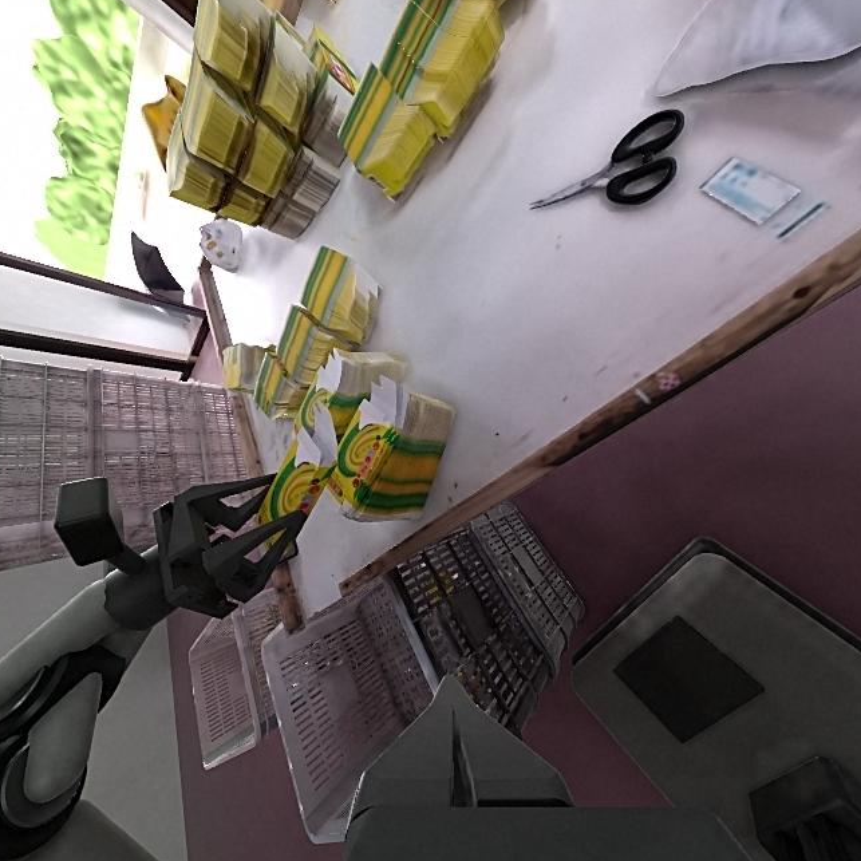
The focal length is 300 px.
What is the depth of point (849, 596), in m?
0.601
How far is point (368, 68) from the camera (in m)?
0.433
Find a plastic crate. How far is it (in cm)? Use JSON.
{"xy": [473, 611], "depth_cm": 62.0}
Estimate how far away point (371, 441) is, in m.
0.365
